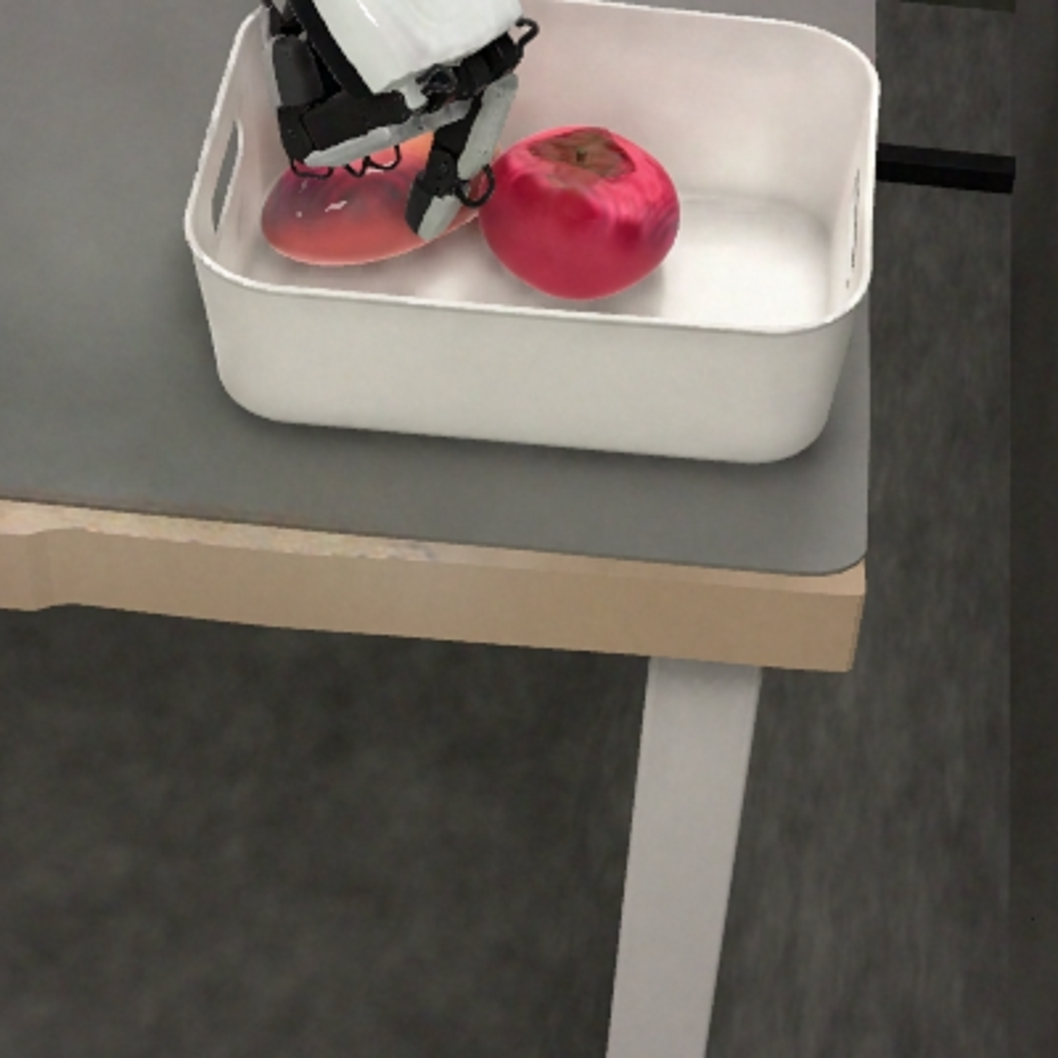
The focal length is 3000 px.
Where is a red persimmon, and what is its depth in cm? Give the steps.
Location: (601, 234)
Edge pixels: (512, 145), (643, 277)
Size in pixels = √((643 - 512)² + (277 - 145)²) = 186 px
True size ≈ 8.2 cm
Distance = focal length · true size / size in pixels = 3000 · 8.2 / 186 = 132.3 cm
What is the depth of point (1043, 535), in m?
2.137
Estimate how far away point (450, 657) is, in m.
2.243
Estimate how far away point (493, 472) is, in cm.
126.6
